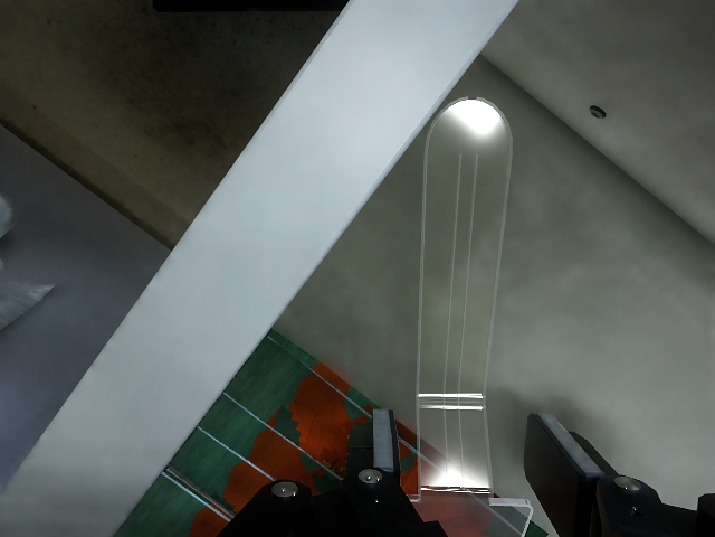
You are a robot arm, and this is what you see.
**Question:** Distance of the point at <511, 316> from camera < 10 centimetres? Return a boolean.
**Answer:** false

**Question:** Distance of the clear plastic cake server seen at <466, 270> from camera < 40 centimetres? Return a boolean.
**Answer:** true

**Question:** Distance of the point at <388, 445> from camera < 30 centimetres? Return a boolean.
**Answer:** true

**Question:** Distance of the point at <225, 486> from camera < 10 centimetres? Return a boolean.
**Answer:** false

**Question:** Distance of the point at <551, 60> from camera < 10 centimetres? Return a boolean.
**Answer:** false

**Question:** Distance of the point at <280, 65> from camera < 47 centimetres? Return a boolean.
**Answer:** false

